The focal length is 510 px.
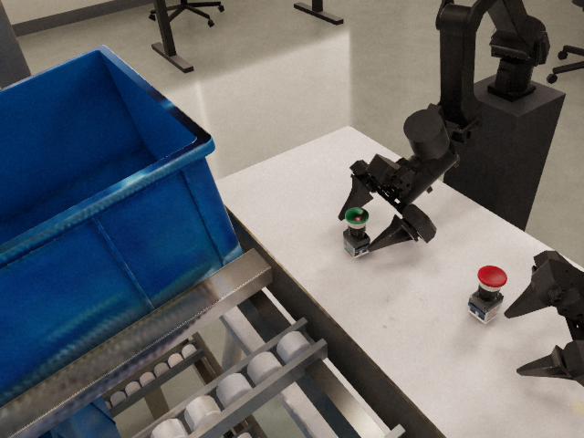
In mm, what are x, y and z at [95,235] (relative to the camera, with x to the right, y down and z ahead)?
(-196, 17, 506)

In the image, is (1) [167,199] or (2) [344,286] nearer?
(1) [167,199]

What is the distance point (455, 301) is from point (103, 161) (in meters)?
0.605

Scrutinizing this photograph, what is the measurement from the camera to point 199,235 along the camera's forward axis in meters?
0.582

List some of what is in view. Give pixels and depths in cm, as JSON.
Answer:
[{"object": "red button", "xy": [487, 290], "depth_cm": 70.5}, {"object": "green button", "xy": [353, 235], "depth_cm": 83.8}]

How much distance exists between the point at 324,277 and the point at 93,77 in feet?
1.549

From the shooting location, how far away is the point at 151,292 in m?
0.584

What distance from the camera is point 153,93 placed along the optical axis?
24.00 inches

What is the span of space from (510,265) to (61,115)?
2.429 feet

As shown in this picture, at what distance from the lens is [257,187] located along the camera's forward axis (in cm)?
103.8

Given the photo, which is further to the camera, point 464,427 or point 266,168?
point 266,168

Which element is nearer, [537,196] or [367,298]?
[367,298]

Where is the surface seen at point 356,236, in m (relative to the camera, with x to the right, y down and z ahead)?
(0.106, 0.029, 0.838)

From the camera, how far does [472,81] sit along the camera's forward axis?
2.526 feet

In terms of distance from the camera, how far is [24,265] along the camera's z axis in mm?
478

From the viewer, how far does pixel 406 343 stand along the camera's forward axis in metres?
0.724

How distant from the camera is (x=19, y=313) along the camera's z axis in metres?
0.501

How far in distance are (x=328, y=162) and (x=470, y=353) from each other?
0.520 m
